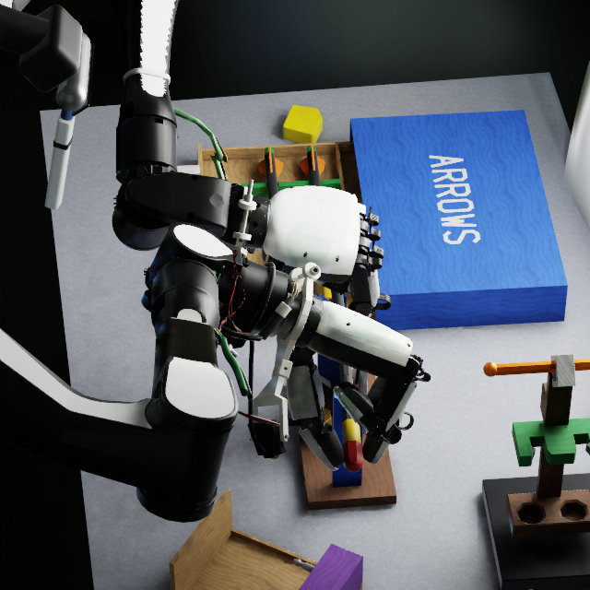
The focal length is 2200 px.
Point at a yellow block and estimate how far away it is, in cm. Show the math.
Pixel: (298, 128)
Edges: (284, 122), (322, 127)
Apparent size = sqrt((322 - 284)**2 + (127 - 122)**2) = 38 px
Physical size ~ 4.5 cm
Depth = focal length * physical size / apparent size = 2200 * 4.5 / 38 = 260.5 cm
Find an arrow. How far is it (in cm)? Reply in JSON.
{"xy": [312, 161], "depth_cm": 247.2}
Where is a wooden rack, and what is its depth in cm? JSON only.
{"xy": [531, 521], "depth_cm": 205.7}
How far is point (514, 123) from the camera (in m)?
2.490
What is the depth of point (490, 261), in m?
2.312
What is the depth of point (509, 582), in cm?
203.0
